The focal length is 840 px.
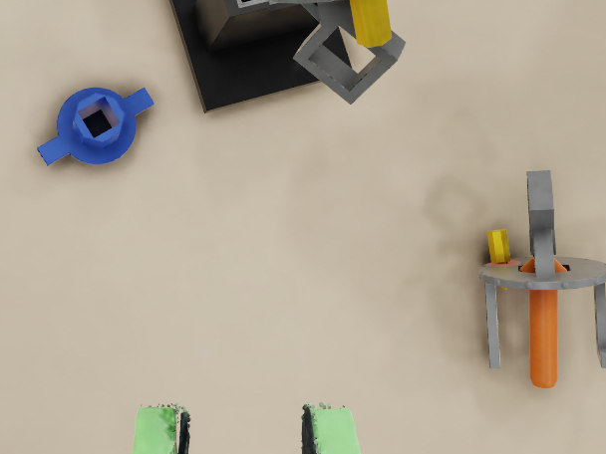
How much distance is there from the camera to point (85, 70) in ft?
1.364

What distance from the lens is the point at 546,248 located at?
0.431 metres

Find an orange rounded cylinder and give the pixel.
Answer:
(540, 376)

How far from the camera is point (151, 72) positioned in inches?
16.76

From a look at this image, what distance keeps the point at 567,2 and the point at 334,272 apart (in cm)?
21.6

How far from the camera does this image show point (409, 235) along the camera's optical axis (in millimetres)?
461

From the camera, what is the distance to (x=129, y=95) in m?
0.421

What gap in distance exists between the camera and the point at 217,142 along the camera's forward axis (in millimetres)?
433

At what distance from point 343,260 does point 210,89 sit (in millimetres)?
114

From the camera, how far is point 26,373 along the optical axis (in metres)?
0.397

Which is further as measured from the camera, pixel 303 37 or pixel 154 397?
pixel 303 37

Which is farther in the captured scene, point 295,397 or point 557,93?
point 557,93

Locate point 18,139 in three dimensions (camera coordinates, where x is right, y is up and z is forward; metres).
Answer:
(-0.141, 0.043, 0.403)

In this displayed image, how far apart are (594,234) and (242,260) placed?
0.675 ft

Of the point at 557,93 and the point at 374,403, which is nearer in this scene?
the point at 374,403

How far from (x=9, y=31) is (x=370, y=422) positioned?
0.273 meters

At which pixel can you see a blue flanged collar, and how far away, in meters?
(80, 108), 0.385 meters

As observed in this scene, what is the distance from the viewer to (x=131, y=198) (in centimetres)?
41.8

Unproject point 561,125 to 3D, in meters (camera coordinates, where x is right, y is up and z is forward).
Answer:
(0.148, 0.059, 0.494)
